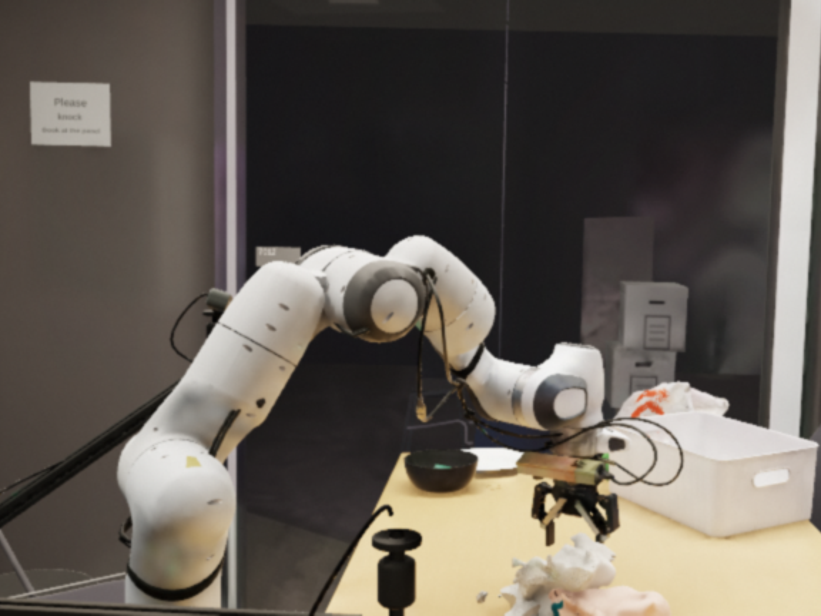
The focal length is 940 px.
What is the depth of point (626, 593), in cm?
137.3
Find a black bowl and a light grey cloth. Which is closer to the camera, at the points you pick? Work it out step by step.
Black bowl: at (421, 462), depth ~ 222.1 cm
Light grey cloth: at (545, 578), depth ~ 139.9 cm
Comparison: 139.9 < 222.1
Answer: light grey cloth
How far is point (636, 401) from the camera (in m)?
2.47
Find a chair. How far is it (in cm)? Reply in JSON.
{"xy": [117, 596], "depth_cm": 209.2}
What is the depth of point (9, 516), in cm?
138.3
